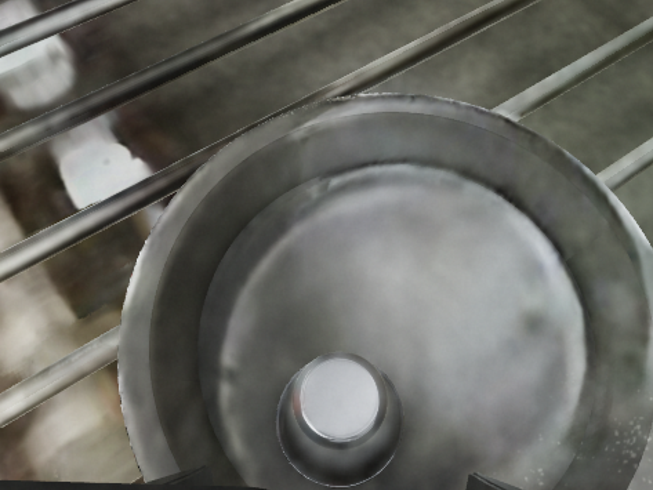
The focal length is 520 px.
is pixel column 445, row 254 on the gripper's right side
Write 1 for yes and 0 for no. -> 1
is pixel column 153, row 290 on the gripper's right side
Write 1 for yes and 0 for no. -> 0
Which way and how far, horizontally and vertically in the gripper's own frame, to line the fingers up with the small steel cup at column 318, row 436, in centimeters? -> 0.9 centimeters to the left, then 2.0 centimeters down.
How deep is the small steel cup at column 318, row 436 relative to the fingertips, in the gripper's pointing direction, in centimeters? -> ~3.6 centimeters.
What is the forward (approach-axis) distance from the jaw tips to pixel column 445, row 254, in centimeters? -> ~16.2 centimeters.
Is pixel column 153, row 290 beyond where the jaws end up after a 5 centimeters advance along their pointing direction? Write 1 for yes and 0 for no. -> 1
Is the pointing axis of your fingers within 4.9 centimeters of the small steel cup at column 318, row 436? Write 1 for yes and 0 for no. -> 1
